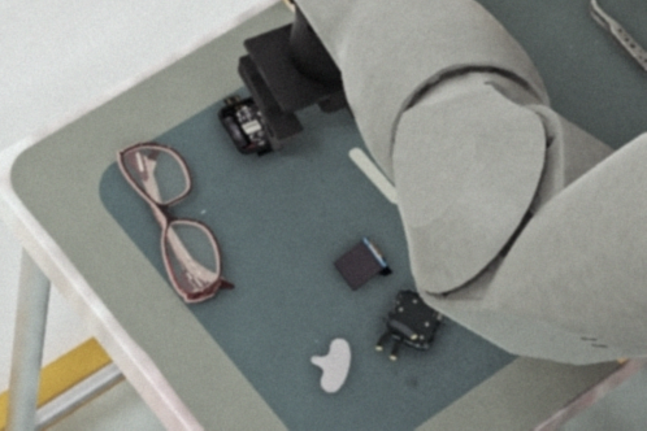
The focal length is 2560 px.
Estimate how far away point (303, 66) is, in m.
1.792
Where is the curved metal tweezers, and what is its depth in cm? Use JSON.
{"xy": [609, 27], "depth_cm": 200.1}
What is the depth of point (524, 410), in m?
1.798
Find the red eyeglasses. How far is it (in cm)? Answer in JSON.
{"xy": [190, 236], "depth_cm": 182.5}
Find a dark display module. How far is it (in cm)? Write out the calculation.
Location: (351, 269)
Endpoints: (345, 279), (380, 253)
Size in pixels = sqrt((380 - 345)^2 + (279 - 253)^2) = 44 px
Actual size: about 3.2 cm
Distance from the camera = focal length * actual size / size in pixels = 2560 * 3.2 / 44 = 186.2 cm
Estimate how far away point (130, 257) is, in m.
1.833
